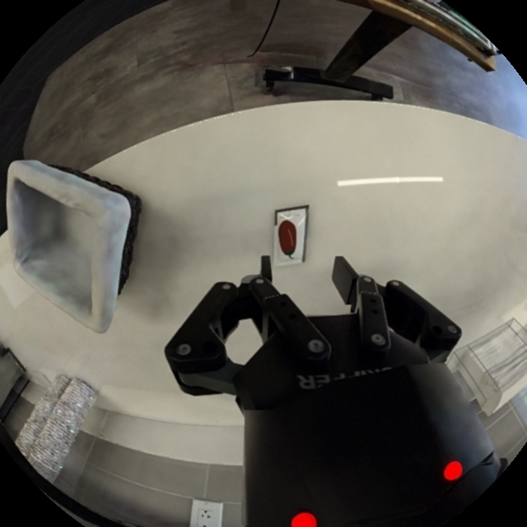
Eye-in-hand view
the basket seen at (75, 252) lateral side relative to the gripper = left
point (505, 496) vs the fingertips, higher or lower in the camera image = lower
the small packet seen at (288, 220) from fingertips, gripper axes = 0.4 centimeters to the left, then 2.1 centimeters up, then 6.2 centimeters forward
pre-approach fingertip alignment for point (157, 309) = 17.6 centimeters to the left, then 10.0 centimeters down
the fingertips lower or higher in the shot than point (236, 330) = higher
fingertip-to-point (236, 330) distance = 16.2 centimeters
